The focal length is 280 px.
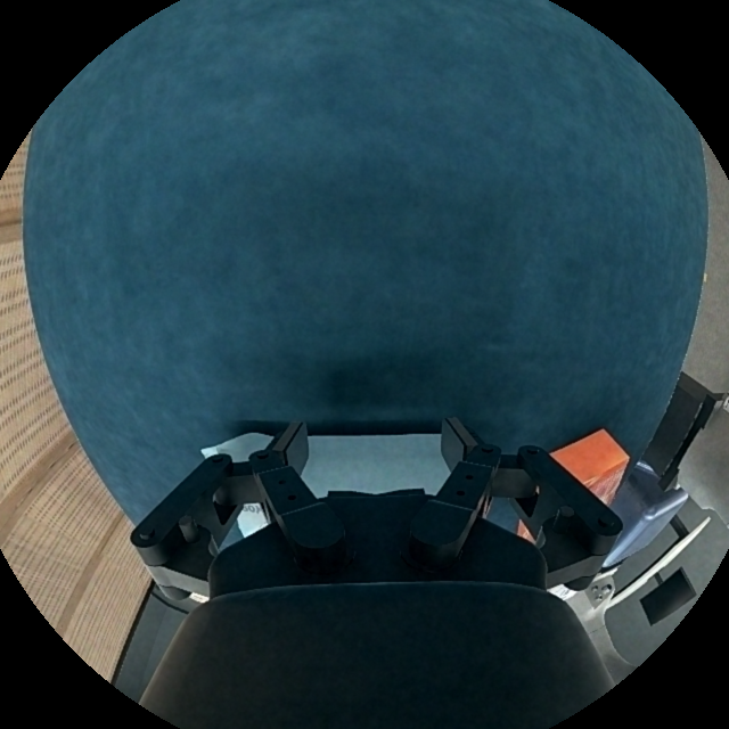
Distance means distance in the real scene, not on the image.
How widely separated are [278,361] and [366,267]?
7.6 cm

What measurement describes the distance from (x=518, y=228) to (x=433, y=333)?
0.263 ft

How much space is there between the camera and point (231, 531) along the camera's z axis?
25.3 centimetres

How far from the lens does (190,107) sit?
0.10 metres

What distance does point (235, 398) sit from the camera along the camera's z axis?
177 mm

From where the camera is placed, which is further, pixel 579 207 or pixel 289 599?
pixel 579 207

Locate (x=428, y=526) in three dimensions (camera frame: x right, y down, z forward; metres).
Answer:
(0.014, 0.036, 0.054)

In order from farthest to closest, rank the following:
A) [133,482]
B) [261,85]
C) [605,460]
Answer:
[133,482] → [605,460] → [261,85]

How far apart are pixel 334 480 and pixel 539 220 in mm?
184

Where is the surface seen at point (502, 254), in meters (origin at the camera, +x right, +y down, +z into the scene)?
(0.077, -0.061, 0.136)

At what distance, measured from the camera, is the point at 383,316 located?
153 millimetres

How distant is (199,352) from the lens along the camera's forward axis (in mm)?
163

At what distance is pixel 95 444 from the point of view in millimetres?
213

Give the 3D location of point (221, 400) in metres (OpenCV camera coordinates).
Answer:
(-0.100, 0.025, 0.178)

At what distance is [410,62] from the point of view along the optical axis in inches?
3.48

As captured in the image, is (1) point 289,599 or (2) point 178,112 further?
(2) point 178,112

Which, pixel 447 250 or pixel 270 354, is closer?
pixel 447 250

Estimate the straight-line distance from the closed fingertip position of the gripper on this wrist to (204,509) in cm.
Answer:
9.6

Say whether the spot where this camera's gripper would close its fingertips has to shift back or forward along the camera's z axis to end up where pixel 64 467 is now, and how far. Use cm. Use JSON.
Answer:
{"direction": "forward", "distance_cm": 21.7}

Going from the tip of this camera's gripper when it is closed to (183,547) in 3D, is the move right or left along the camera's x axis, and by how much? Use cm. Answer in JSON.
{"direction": "left", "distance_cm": 5.7}

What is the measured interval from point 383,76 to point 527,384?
0.690ft

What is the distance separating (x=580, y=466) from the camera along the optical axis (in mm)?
171

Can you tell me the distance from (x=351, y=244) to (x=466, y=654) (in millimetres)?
152

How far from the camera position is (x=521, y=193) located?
12.0 cm

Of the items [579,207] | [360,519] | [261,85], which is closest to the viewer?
[360,519]

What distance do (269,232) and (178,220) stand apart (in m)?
0.06

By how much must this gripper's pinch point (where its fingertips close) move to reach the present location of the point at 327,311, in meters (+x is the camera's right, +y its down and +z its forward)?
(-0.026, -0.068, 0.002)
